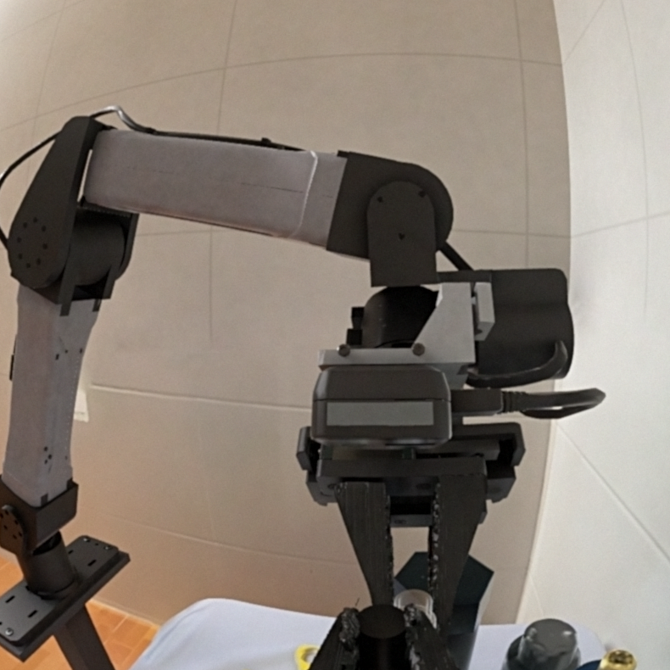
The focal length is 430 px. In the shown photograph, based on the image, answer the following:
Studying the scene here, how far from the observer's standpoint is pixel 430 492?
17.6cm

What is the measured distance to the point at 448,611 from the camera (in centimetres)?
13.8

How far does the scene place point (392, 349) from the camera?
137 millimetres

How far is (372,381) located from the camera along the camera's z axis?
124mm

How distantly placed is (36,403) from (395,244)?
0.303 meters

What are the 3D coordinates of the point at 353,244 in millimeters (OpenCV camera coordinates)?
(9, -48, 227)

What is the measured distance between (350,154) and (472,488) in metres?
0.178

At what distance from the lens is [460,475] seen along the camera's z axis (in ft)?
0.532

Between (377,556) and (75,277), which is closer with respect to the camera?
(377,556)

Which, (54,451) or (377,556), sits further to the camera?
(54,451)

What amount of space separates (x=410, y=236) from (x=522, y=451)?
4.74 inches

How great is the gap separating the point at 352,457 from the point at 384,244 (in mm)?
109

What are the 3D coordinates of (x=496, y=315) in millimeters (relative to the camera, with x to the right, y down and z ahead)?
(91, -11, 229)

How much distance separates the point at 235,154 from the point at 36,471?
30.9 centimetres

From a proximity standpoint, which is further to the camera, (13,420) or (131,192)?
(13,420)

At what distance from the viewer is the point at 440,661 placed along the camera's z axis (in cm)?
6.2

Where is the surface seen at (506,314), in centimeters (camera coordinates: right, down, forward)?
(9.7, -1.2, 22.9)

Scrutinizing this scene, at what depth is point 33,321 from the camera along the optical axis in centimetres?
27.3

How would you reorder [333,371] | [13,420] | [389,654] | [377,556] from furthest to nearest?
[13,420] > [377,556] > [333,371] > [389,654]

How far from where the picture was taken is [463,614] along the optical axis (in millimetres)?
226

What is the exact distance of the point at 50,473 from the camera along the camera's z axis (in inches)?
12.34

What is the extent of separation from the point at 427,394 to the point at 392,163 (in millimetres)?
147

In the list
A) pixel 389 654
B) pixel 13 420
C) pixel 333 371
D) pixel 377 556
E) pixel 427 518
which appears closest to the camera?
pixel 389 654
